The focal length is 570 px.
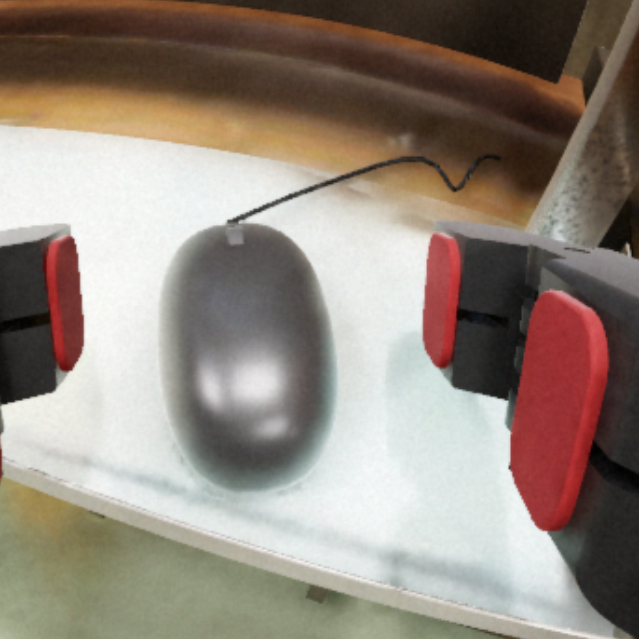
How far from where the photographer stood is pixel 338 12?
373 millimetres

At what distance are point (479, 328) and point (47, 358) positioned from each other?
104 mm

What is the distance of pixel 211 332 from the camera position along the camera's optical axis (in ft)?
0.540

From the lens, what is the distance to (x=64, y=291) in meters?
0.132

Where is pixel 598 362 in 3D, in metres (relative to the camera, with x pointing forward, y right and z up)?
(0.068, 0.036, -0.004)

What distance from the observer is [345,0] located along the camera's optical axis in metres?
0.364

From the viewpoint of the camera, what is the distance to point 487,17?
1.124ft

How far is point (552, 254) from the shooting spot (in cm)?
10.5

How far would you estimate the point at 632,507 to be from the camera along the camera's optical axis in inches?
2.44

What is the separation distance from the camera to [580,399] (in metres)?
0.070

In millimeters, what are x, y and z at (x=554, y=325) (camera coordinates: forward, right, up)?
(82, 35, 0)

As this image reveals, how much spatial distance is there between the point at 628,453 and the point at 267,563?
4.98 inches

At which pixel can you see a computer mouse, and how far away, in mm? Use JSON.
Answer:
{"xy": [252, 332], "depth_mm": 165}
